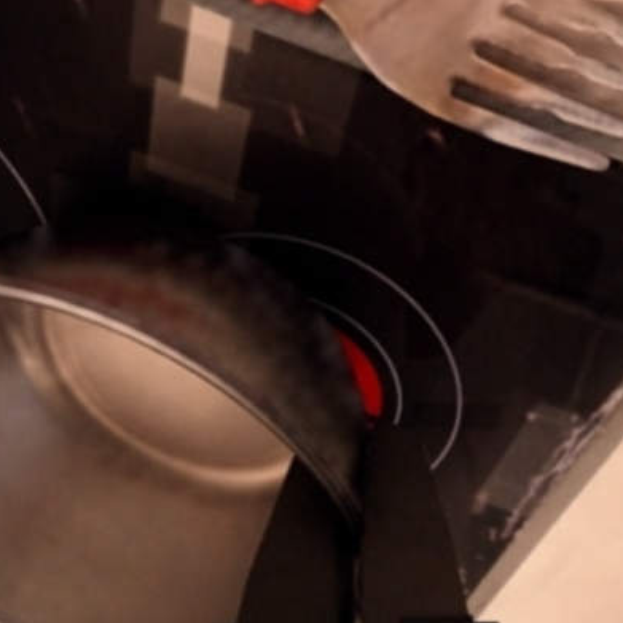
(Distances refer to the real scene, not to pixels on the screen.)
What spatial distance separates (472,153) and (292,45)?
0.129 ft

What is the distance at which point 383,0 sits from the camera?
0.10 m

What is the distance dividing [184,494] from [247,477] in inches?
0.81

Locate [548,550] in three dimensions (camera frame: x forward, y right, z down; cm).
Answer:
(17.8, 7.0, 7.0)

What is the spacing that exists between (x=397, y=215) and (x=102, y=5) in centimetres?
6.9

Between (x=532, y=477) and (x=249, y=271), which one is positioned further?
(x=532, y=477)

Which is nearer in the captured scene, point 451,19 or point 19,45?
point 451,19

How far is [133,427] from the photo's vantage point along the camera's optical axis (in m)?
0.19

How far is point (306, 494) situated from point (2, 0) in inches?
4.38

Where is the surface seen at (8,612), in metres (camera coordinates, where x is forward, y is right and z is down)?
(0.165, -0.073, 0.073)

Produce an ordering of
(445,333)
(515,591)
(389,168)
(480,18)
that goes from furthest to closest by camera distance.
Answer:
(515,591) > (445,333) > (389,168) > (480,18)

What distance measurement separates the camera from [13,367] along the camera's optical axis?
173 mm

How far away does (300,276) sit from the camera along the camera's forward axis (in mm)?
139

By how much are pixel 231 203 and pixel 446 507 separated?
0.341ft

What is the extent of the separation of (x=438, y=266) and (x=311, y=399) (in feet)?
0.14

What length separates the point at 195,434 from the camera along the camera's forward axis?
0.592ft

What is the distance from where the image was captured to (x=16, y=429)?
0.18 m

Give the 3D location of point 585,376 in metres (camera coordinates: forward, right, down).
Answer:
(0.134, 0.062, 0.015)

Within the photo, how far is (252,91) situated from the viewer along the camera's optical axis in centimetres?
11.6

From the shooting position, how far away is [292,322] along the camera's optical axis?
116 mm

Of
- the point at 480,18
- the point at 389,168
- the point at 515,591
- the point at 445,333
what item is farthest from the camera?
the point at 515,591

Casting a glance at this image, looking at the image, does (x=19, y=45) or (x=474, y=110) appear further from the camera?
(x=19, y=45)

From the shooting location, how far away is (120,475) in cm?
19.0
